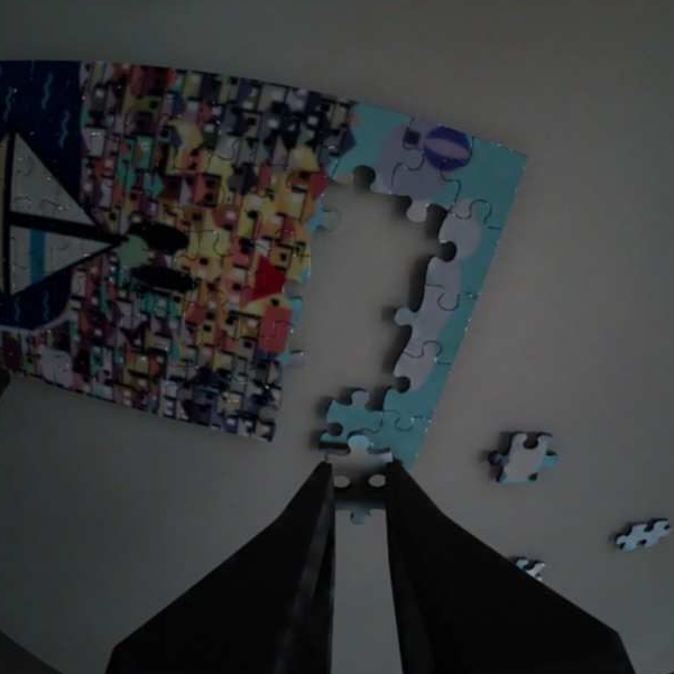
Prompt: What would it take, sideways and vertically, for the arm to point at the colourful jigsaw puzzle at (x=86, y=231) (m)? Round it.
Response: 0.07 m to the left; 0.06 m up

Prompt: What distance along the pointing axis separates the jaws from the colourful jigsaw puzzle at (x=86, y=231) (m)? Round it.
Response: 0.03 m

